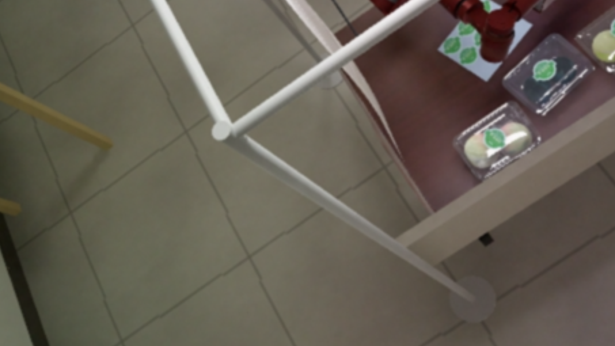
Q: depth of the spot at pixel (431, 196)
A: About 1.8 m.
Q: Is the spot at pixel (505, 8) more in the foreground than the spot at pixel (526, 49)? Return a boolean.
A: True
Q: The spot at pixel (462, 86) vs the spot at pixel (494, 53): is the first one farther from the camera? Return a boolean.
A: True
